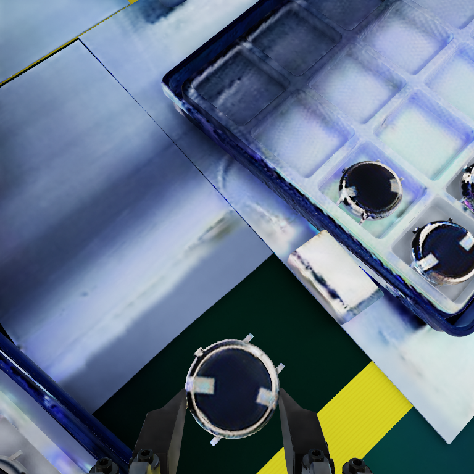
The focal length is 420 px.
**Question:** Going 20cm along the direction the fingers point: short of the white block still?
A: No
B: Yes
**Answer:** A

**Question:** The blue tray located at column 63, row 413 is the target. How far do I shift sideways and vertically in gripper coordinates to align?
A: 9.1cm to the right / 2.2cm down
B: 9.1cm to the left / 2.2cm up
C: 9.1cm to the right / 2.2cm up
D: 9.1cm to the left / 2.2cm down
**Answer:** D

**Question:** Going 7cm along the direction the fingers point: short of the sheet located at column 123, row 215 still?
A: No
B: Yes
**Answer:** B

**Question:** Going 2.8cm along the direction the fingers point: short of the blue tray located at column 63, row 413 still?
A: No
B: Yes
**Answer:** A

